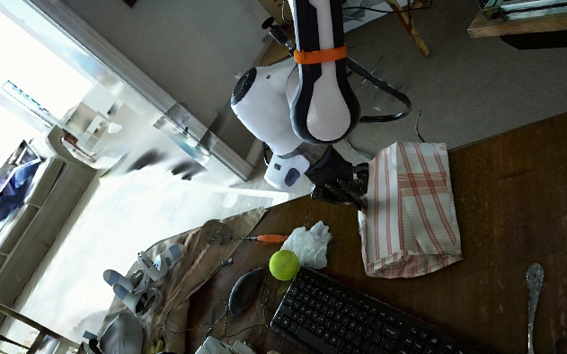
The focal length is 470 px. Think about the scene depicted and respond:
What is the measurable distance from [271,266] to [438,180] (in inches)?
14.95

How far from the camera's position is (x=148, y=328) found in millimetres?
1231

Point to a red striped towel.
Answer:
[407,177]

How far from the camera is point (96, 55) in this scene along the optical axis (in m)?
2.397

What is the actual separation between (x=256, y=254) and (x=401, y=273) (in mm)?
421

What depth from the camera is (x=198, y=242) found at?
4.358ft

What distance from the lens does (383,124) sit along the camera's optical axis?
8.072ft

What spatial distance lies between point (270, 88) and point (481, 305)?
458mm

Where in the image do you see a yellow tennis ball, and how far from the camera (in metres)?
(285, 259), 0.970 metres

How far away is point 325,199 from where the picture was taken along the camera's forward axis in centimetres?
89.7

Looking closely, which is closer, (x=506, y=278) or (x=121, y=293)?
(x=506, y=278)

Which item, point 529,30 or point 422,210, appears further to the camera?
point 529,30

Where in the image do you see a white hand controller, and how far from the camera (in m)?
[138,299], 1.288 m

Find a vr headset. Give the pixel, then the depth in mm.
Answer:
(119, 340), 1200 mm

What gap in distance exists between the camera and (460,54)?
2.383 metres

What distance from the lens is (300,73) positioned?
2.039 ft

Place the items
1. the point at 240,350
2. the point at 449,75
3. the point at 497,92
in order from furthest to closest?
the point at 449,75
the point at 497,92
the point at 240,350

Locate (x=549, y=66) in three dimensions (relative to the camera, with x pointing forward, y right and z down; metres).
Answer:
(1.951, 1.115, -0.461)

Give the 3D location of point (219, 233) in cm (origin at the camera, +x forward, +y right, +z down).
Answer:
(127.2, -17.4, 15.3)

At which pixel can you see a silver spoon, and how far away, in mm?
(536, 276), 669 mm

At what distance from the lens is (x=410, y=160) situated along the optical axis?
909mm

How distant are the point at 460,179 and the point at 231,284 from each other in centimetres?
58.9
